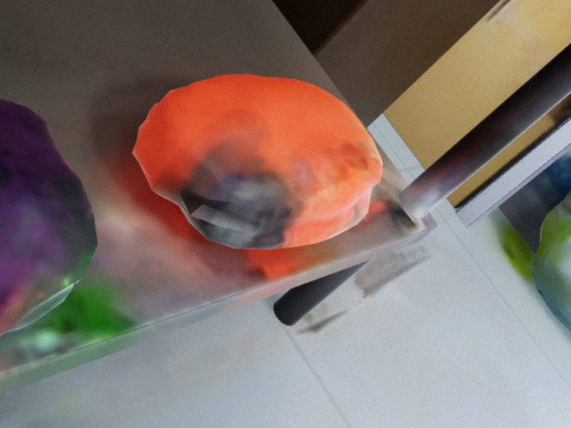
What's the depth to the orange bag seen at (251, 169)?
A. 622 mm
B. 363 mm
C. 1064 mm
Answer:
A
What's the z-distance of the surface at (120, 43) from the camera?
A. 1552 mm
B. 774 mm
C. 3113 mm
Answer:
B
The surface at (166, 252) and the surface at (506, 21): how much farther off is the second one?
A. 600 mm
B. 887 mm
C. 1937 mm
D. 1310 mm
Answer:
B
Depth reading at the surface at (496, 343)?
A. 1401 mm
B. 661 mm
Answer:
A
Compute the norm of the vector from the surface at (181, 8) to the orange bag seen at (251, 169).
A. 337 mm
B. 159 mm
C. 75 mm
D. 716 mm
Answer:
A
